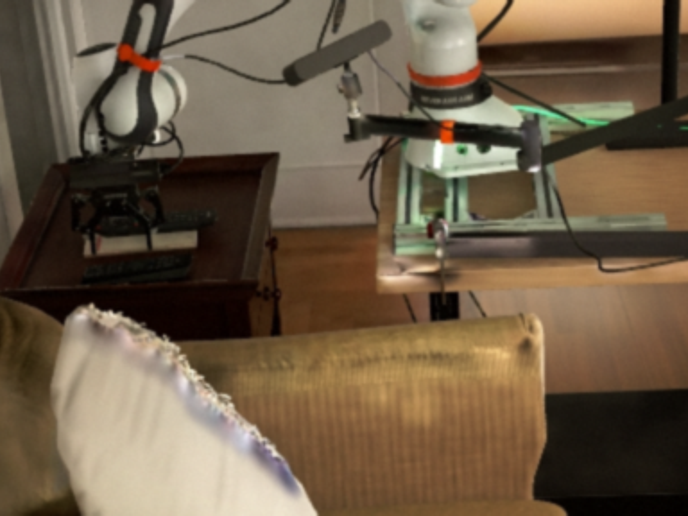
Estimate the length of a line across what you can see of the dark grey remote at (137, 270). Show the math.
Physical size ≈ 17.7 cm
Opposite edges: (82, 277), (191, 264)
Apparent size = sqrt((191 - 82)^2 + (277 - 264)^2) = 110 px
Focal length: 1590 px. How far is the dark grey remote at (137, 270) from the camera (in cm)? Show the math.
Distance from the camera = focal length * physical size / apparent size = 1590 * 17.7 / 110 = 255.8 cm
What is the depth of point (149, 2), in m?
2.351
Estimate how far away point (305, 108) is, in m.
4.043
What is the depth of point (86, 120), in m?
2.403
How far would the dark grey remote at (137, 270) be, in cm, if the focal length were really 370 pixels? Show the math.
Distance from the camera = focal length * physical size / apparent size = 370 * 17.7 / 110 = 59.5 cm
